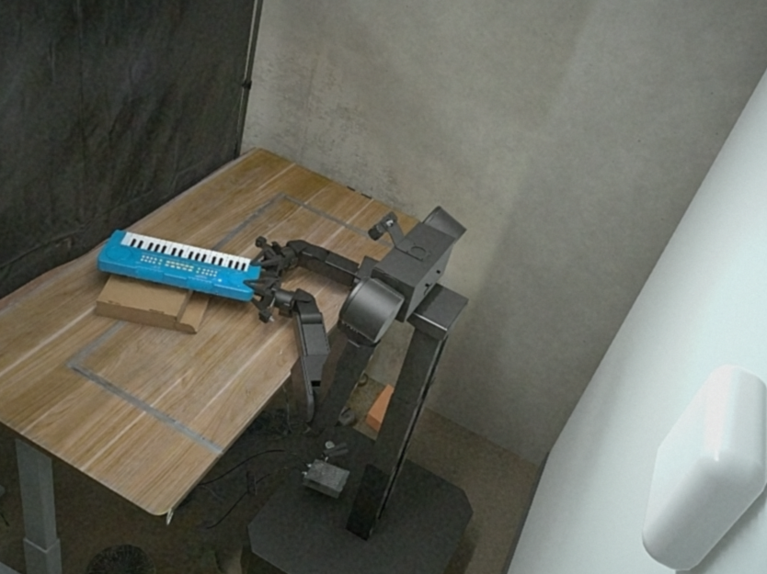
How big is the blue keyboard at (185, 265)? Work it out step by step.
Real span ~ 39.5 cm
Edge pixels: (103, 248), (245, 279)
Span in the image = sqrt((245 - 103)**2 + (279 - 248)**2) = 145 px
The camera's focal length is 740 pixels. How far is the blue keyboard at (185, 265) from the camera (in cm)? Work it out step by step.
Depth = focal length * real span / span in the image = 740 * 39.5 / 145 = 201.6 cm
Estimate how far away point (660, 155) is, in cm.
231.5
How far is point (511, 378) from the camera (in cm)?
297.7
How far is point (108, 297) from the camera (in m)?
2.012
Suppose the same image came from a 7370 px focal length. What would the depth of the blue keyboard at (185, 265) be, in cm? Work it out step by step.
Depth = focal length * real span / span in the image = 7370 * 39.5 / 145 = 2007.7 cm
